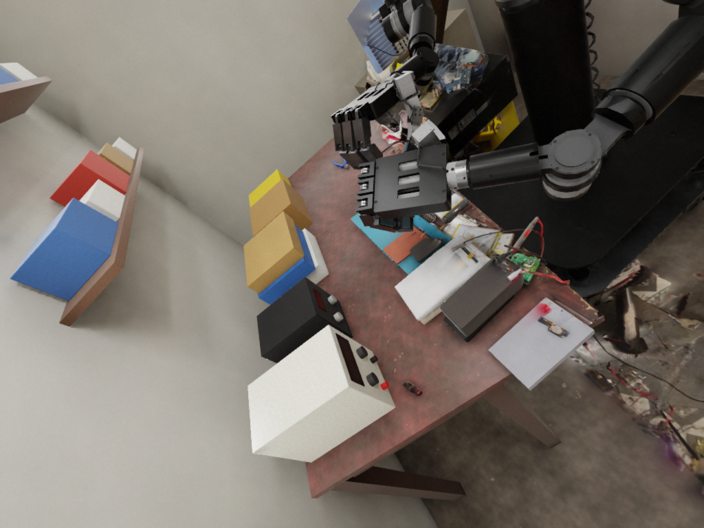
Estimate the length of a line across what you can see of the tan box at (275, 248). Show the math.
True span ≈ 18.5 cm
Edge pixels: (246, 274), (296, 231)
Span in pixels = sqrt((296 - 246)^2 + (274 - 231)^2) = 66 px
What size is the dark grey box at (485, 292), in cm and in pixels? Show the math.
True span ≈ 16.2 cm
Edge pixels: (450, 327), (516, 264)
Span in pixels = sqrt((516 - 450)^2 + (327 - 264)^2) = 91 px
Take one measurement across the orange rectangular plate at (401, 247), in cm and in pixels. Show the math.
True span ≈ 9.5 cm
Edge pixels: (389, 257), (422, 232)
Span in pixels = sqrt((422 - 389)^2 + (257 - 232)^2) = 41 px
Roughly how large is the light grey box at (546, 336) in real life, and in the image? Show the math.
True span ≈ 13.1 cm
Edge pixels: (509, 370), (571, 314)
Span in pixels = sqrt((571 - 509)^2 + (370 - 314)^2) = 84 px
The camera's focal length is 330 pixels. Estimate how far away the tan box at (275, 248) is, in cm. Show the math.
Distance from the camera = focal length * true span / span in pixels = 330 * 18.5 / 66 = 92.5 cm
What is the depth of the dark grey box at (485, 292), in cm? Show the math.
Distance from the camera = focal length * true span / span in pixels = 330 * 16.2 / 91 = 58.7 cm
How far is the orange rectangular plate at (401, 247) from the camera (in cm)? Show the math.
Distance from the camera = focal length * true span / span in pixels = 330 * 9.5 / 41 = 76.5 cm
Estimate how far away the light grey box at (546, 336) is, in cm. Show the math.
Distance from the camera = focal length * true span / span in pixels = 330 * 13.1 / 84 = 51.5 cm
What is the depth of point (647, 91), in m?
0.412
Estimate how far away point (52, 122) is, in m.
1.323
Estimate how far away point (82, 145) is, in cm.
137.0
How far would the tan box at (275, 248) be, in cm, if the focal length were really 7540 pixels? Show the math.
Distance from the camera = focal length * true span / span in pixels = 7540 * 18.5 / 66 = 2113.5 cm
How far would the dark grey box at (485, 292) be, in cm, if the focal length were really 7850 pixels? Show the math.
Distance from the camera = focal length * true span / span in pixels = 7850 * 16.2 / 91 = 1397.5 cm
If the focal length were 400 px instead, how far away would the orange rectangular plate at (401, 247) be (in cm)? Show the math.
Distance from the camera = focal length * true span / span in pixels = 400 * 9.5 / 41 = 92.7 cm
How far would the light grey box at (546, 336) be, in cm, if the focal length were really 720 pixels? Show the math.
Distance from the camera = focal length * true span / span in pixels = 720 * 13.1 / 84 = 112.3 cm
